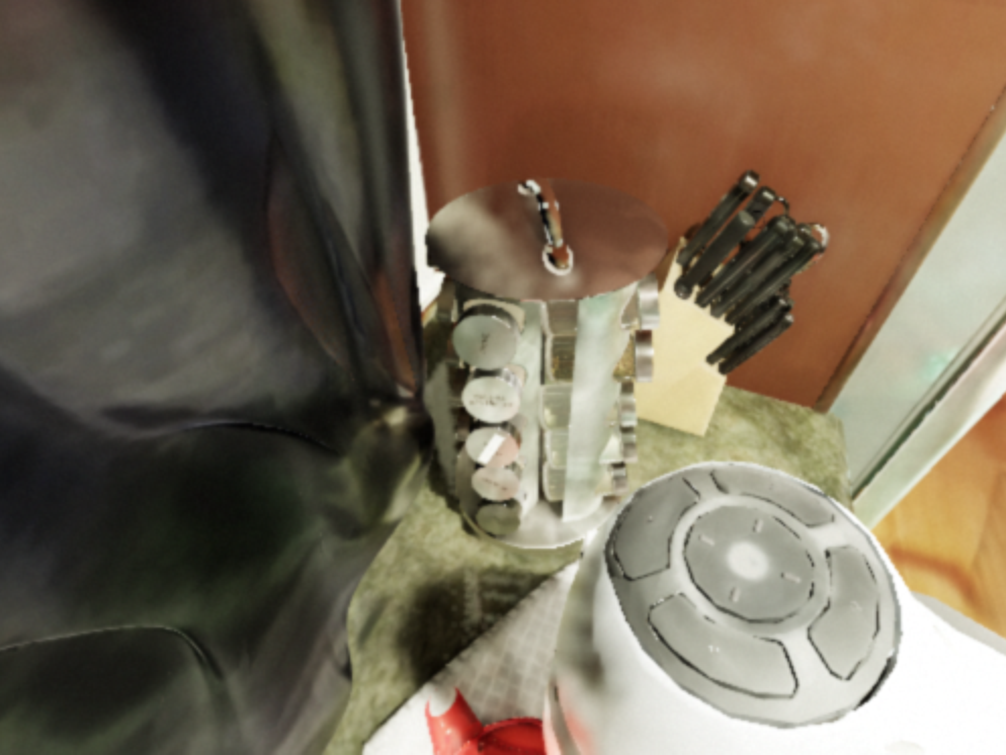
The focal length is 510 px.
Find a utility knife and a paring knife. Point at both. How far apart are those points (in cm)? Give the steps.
Utility knife: at (753, 276), depth ≈ 49.2 cm
Paring knife: at (731, 316), depth ≈ 53.5 cm
Gap across the image ≈ 3.7 cm
Depth gap = 53.5 - 49.2 = 4.3 cm
Distance = √(gap across the image² + depth gap²) = √(3.7² + 4.3²) = 5.7 cm
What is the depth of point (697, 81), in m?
0.505
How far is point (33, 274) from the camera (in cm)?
27.3
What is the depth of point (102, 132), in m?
0.293
